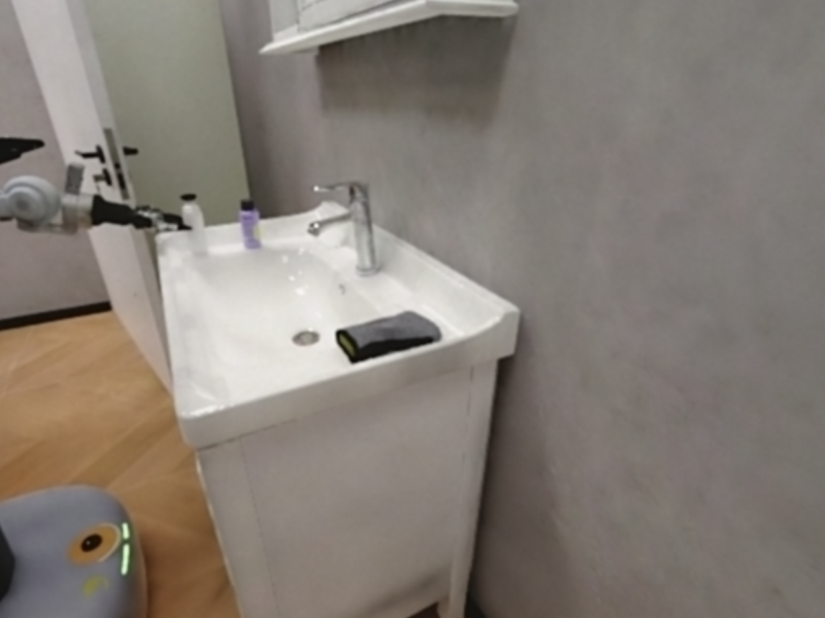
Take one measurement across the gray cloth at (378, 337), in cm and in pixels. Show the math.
Real size ~ 15.1 cm
Edge pixels: (341, 347), (434, 323)
Size in the image = sqrt((434 - 341)**2 + (347 - 323)**2) = 96 px
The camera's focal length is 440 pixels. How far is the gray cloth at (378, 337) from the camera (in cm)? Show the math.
Depth = focal length * real size / size in the image = 440 * 15.1 / 96 = 69.2 cm
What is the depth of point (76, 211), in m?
0.917
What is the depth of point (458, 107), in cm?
69.2
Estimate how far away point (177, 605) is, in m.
1.088
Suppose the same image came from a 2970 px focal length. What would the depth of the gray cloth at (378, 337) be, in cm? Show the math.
Depth = focal length * real size / size in the image = 2970 * 15.1 / 96 = 467.2 cm
